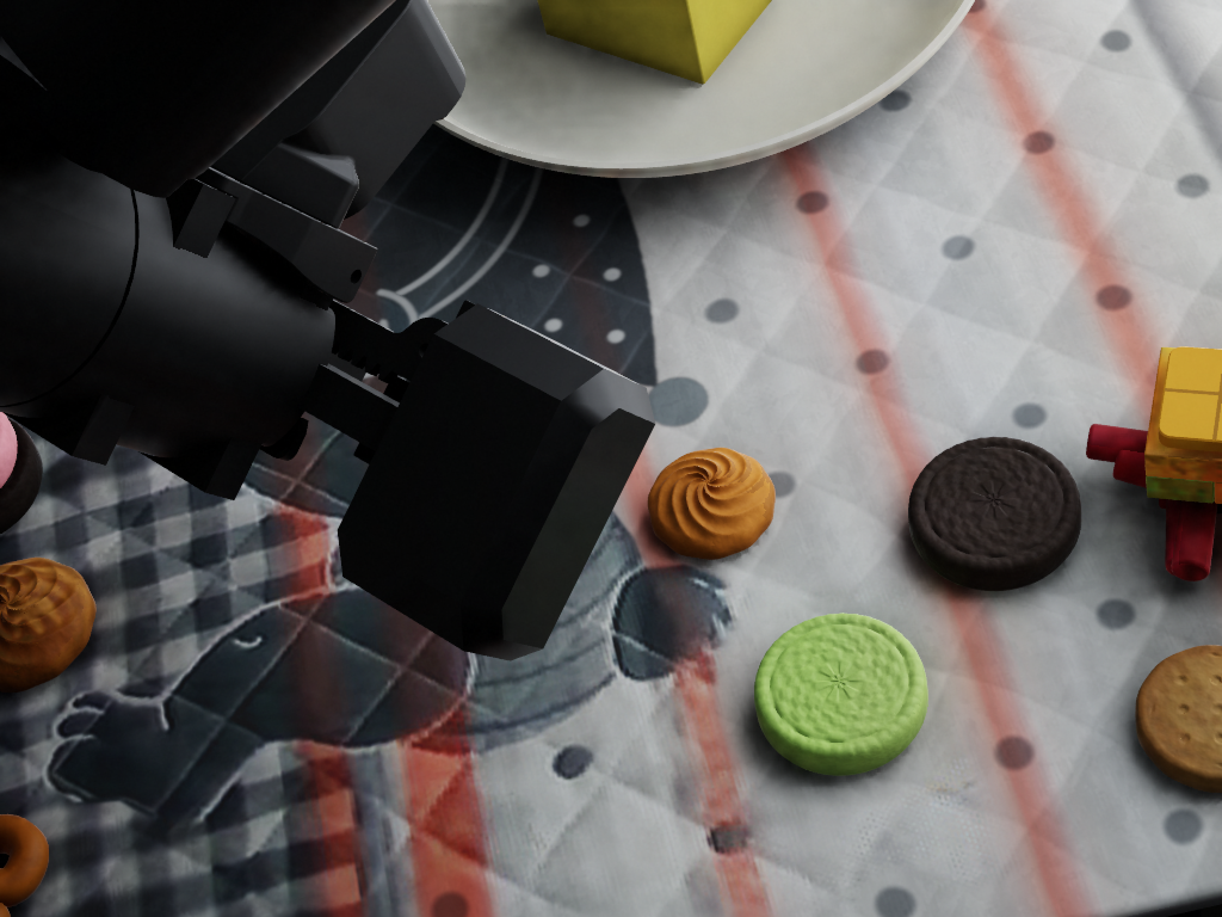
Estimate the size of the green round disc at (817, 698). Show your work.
Actual size ~ 4.1 cm
Edge pixels: (756, 711), (925, 677)
Apparent size = sqrt((925 - 756)**2 + (711 - 677)**2) = 172 px
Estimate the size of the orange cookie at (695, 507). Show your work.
Actual size ~ 3.3 cm
Edge pixels: (650, 519), (774, 488)
Apparent size = sqrt((774 - 650)**2 + (519 - 488)**2) = 128 px
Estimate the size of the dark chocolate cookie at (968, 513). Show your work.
Actual size ~ 4.2 cm
Edge pixels: (908, 513), (1080, 513)
Apparent size = 1080 - 908 = 172 px
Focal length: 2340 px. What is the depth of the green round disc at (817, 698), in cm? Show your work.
Distance from the camera = focal length * actual size / apparent size = 2340 * 4.1 / 172 = 55.8 cm
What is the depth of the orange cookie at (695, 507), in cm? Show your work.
Distance from the camera = focal length * actual size / apparent size = 2340 * 3.3 / 128 = 60.3 cm
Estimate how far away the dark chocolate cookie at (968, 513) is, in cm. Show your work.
Distance from the camera = focal length * actual size / apparent size = 2340 * 4.2 / 172 = 57.1 cm
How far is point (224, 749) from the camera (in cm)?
59.0
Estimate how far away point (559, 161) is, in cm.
65.7
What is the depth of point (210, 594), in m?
0.62
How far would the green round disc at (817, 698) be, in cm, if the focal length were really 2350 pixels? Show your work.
Distance from the camera = focal length * actual size / apparent size = 2350 * 4.1 / 172 = 56.0 cm
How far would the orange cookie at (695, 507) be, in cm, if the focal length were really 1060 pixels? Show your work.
Distance from the camera = focal length * actual size / apparent size = 1060 * 3.3 / 128 = 27.3 cm
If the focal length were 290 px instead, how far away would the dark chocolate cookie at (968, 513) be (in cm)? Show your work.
Distance from the camera = focal length * actual size / apparent size = 290 * 4.2 / 172 = 7.1 cm
